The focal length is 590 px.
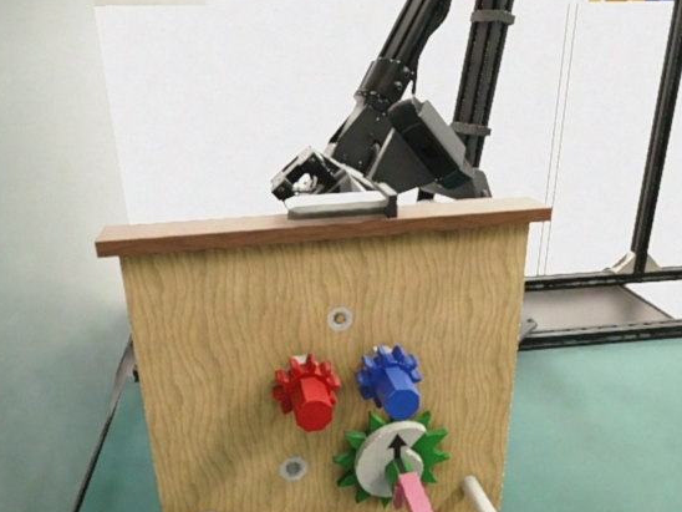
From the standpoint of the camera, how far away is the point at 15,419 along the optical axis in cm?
40.2

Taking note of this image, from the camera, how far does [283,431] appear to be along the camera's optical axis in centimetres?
32.3

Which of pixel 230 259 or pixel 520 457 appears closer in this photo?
pixel 230 259

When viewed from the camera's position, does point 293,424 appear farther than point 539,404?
No

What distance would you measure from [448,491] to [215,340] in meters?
0.180

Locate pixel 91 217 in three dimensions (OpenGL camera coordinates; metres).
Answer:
(-0.258, 0.039, -0.613)

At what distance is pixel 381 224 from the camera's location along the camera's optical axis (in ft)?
0.946

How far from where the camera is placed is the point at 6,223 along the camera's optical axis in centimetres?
42.0

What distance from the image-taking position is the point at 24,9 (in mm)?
484

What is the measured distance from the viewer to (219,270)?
285 mm

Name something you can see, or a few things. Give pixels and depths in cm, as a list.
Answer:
- star wheel (383,455): 32.6 cm
- blue pinion (392,381): 28.4 cm
- red pinion (316,410): 27.1 cm

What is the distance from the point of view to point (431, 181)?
1.665 ft

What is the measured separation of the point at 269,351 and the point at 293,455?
69mm

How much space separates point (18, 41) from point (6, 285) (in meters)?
0.196

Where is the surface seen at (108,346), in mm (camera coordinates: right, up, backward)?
(-247, -97, -624)

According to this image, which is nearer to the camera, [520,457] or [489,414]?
[489,414]

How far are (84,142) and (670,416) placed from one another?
651mm

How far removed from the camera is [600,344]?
0.715 meters
